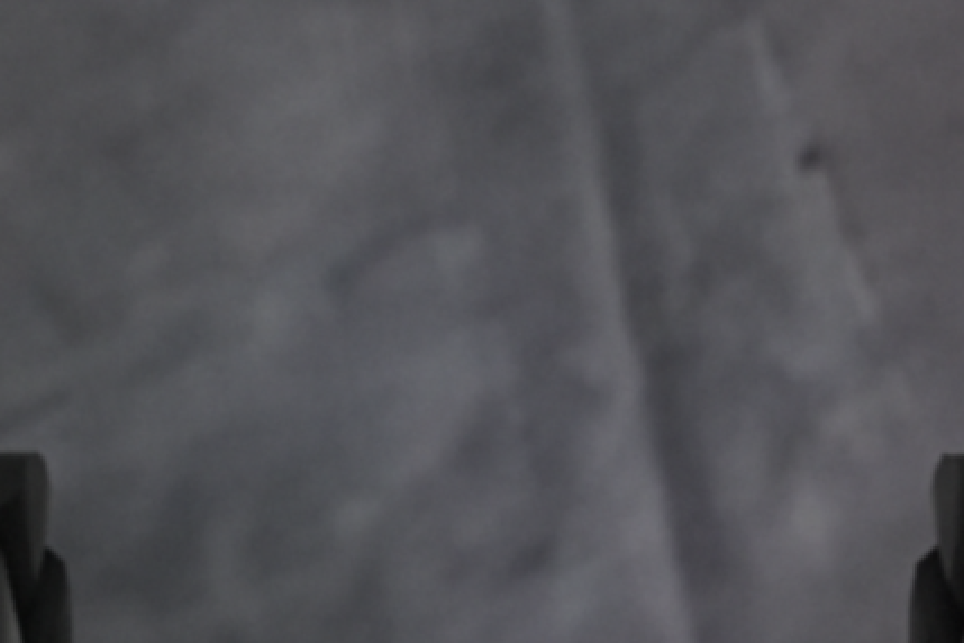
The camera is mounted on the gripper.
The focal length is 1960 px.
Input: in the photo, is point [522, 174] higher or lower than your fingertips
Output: higher
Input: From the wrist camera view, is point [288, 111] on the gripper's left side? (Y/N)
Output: Y
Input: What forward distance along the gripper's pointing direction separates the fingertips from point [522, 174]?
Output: 153 millimetres
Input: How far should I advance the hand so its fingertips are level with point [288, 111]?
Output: 160 millimetres
